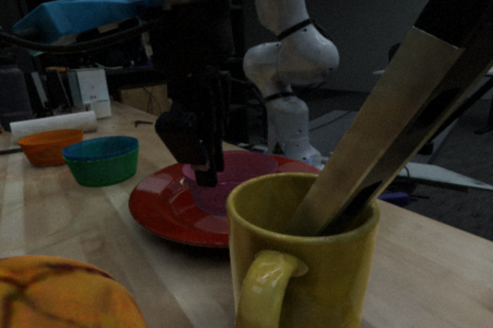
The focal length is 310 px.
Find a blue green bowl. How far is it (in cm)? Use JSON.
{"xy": [84, 151], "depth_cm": 54.0}
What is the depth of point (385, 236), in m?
0.314
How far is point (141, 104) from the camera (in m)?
1.943
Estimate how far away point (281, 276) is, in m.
0.131
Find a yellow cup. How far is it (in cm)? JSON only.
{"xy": [322, 286], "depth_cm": 15.4}
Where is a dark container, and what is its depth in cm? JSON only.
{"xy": [6, 95], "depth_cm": 89.2}
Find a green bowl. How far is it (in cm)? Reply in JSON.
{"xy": [92, 173], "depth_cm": 46.3}
